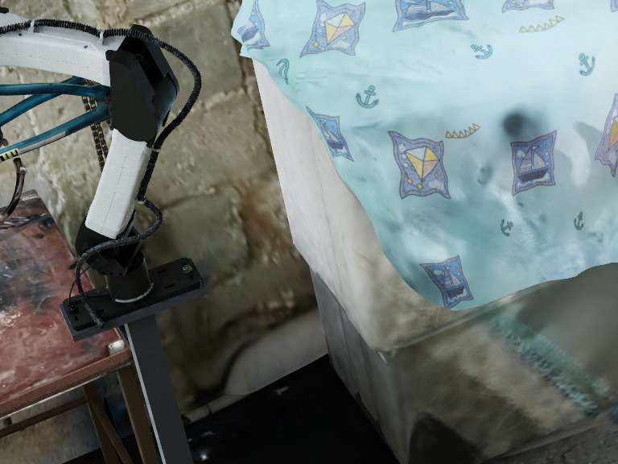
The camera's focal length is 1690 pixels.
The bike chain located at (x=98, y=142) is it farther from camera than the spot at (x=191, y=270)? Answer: Yes.
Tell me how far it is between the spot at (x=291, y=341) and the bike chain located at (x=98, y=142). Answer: Around 0.9 m.
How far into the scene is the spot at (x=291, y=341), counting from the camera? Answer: Around 3.7 m.
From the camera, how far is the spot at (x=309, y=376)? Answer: Around 3.7 m.
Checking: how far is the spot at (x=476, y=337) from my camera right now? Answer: Around 3.2 m.
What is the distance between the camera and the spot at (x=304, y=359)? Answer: Around 3.7 m.
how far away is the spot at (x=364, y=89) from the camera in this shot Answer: Around 2.8 m.
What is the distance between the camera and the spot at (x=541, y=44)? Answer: Around 2.9 m.
